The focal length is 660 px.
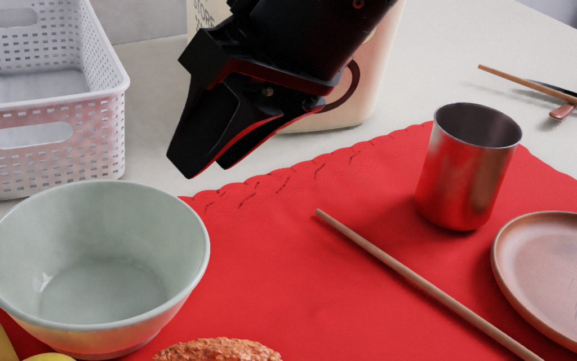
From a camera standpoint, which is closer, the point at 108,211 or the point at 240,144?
the point at 240,144

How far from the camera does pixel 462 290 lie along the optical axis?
1.527ft

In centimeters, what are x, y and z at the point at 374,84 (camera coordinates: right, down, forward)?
(8.1, -9.0, 61.8)

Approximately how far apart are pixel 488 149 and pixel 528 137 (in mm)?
221

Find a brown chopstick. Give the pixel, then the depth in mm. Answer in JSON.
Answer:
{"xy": [393, 264], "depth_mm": 469}

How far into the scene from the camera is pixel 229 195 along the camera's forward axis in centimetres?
52.3

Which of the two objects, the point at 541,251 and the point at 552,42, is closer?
the point at 541,251

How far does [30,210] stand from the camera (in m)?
0.408

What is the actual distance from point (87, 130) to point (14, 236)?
4.51 inches

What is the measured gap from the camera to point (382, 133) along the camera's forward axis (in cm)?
63.6

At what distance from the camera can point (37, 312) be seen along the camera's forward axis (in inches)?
15.50

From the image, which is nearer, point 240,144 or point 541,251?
point 240,144

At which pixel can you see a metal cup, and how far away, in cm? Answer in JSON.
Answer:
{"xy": [480, 151], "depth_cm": 46.8}

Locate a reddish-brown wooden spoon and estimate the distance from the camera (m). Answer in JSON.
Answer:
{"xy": [564, 109], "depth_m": 0.700}

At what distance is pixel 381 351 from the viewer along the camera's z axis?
412mm

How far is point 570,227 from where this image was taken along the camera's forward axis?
0.524 metres

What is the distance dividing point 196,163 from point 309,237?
150 mm

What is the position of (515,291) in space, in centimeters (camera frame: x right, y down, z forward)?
(15.7, 7.7, 45.7)

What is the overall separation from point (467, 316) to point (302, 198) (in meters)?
0.162

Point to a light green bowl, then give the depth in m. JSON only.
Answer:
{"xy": [78, 267], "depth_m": 0.429}

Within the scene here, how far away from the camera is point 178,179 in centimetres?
54.0
